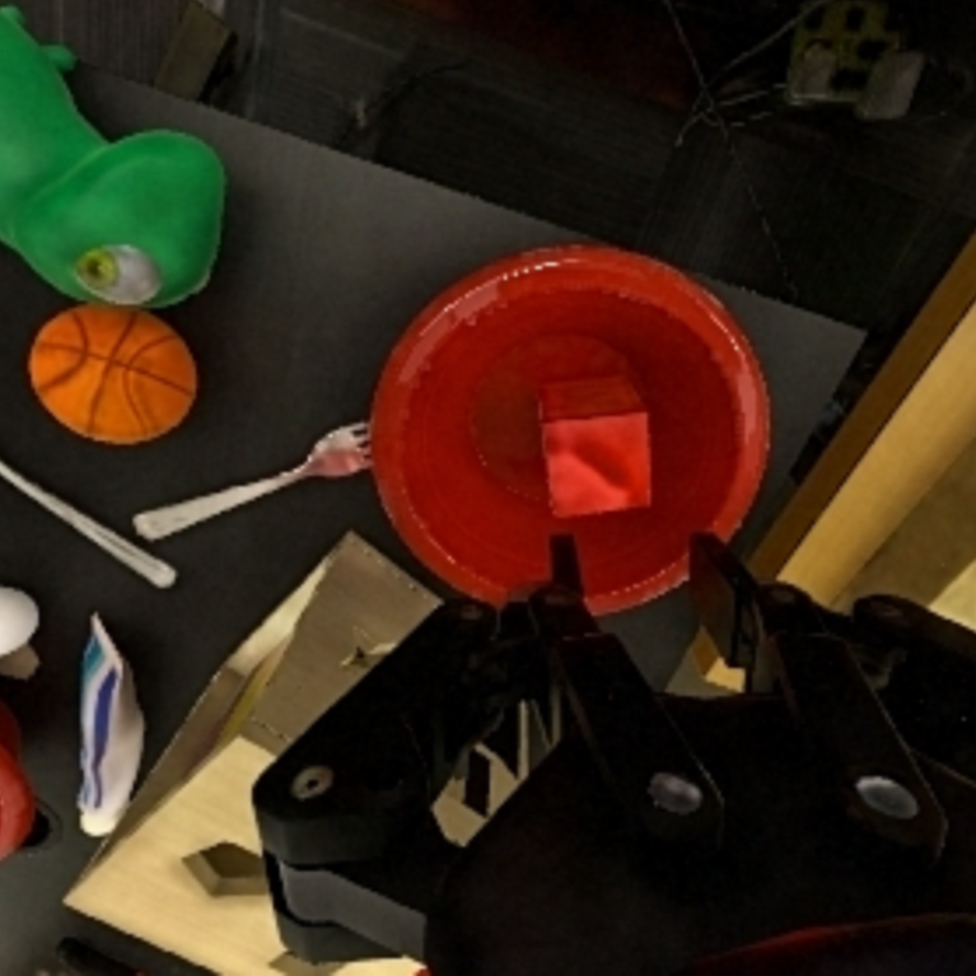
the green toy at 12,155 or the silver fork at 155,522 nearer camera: green toy
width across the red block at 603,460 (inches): 1.7
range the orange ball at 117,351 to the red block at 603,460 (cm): 20.9
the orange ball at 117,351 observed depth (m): 0.228
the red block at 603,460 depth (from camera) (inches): 9.8
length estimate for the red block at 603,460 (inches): 2.6
